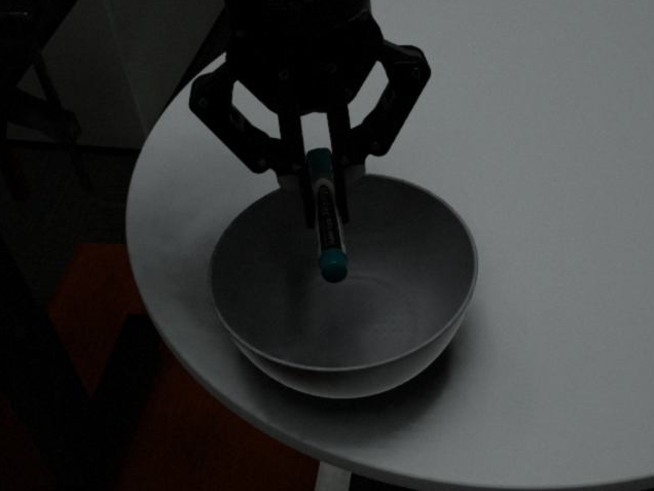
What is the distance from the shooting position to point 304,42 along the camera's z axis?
452 mm

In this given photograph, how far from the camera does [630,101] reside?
29.34 inches

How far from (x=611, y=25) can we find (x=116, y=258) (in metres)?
1.153

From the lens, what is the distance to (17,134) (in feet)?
6.491

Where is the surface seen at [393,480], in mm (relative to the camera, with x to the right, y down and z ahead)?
(40, 142, 527)

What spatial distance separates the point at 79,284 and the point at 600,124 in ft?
3.946

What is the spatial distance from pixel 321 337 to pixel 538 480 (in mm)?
169

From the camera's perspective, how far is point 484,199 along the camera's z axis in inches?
26.69

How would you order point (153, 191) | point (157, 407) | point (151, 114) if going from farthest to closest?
point (151, 114) → point (157, 407) → point (153, 191)

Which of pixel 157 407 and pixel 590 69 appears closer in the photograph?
pixel 590 69

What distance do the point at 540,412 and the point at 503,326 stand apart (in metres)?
0.070

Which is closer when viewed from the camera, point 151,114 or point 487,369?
point 487,369

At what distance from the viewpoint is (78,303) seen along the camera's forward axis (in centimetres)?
165.0

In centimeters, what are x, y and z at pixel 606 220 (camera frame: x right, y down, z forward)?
(20.8, -1.8, 64.9)

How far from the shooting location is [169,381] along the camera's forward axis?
1.498m

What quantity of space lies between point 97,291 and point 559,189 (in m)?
1.176

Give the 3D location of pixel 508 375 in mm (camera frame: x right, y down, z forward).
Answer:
(117, 83, 561)

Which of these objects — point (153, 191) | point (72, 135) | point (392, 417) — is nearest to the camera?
point (392, 417)

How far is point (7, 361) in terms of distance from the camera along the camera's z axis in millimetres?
1051

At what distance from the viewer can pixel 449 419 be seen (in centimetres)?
54.2

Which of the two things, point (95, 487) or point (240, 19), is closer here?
point (240, 19)

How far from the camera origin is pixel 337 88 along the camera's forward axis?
1.510 feet

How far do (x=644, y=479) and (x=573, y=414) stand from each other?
0.180ft
